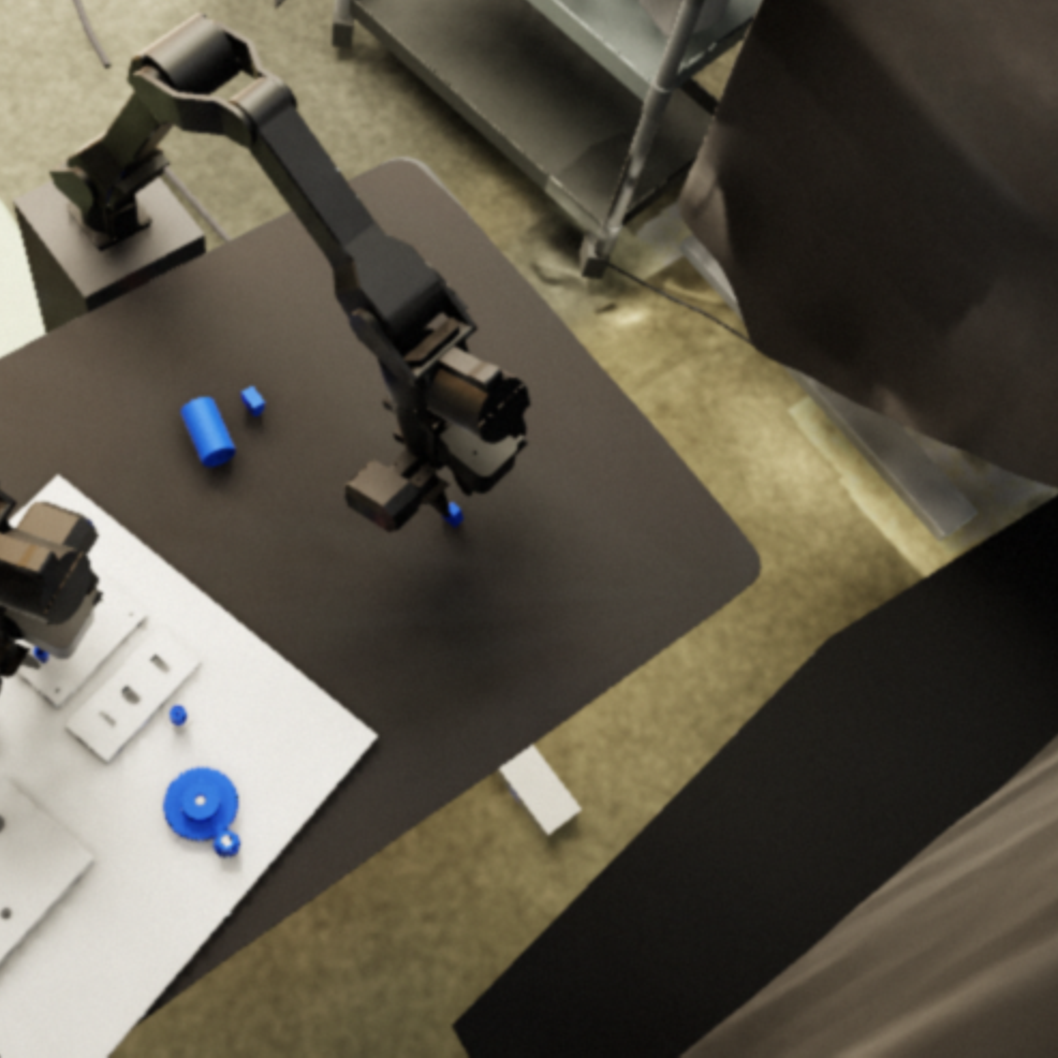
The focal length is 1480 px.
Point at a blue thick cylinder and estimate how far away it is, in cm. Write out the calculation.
Pixel: (211, 425)
Edge pixels: (193, 399), (221, 463)
Span in pixels = sqrt((221 - 193)^2 + (463 - 399)^2) = 70 px
True span: about 6.6 cm
Distance = focal length * true span / span in pixels = 1480 * 6.6 / 70 = 139.5 cm
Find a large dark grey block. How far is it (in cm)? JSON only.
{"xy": [917, 252], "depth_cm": 193.5}
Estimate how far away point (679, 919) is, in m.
2.083
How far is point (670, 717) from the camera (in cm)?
222.8
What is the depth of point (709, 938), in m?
2.076
